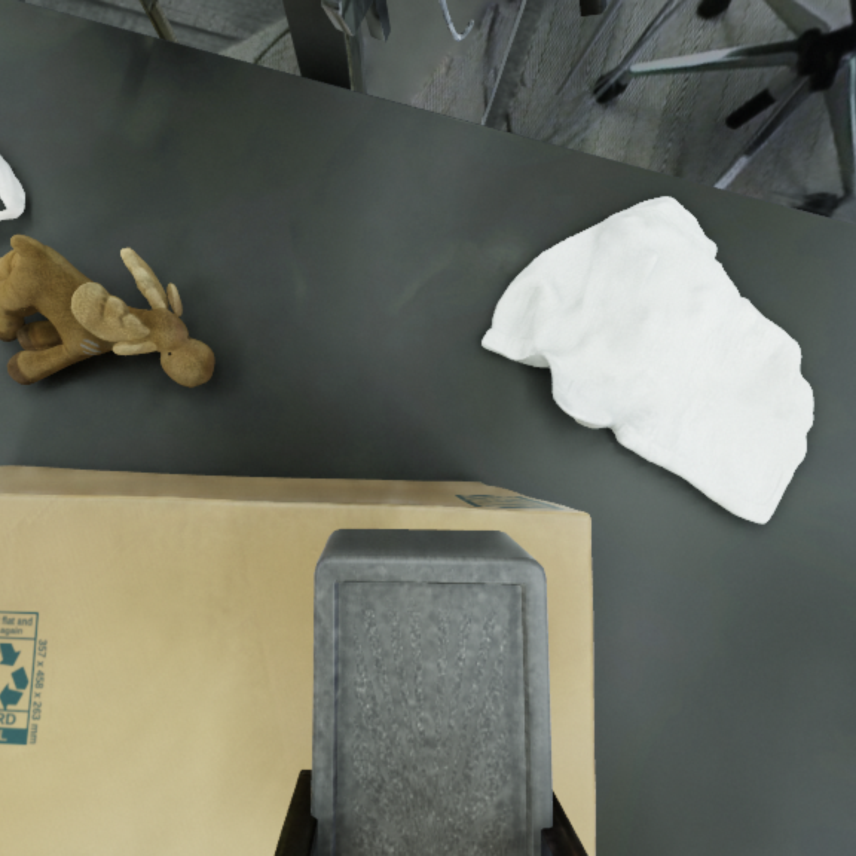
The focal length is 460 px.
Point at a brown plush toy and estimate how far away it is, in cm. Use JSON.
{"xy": [28, 272], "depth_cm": 39.1}
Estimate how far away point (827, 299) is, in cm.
44.4
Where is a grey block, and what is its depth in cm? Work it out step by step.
Location: (407, 610)
Endpoints: (313, 692), (549, 692)
Apparent span = 549 - 313 = 236 px
Real span ≈ 4.8 cm
Depth = focal length * real span / apparent span = 460 * 4.8 / 236 = 9.4 cm
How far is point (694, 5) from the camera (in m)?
1.235
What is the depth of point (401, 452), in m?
0.446
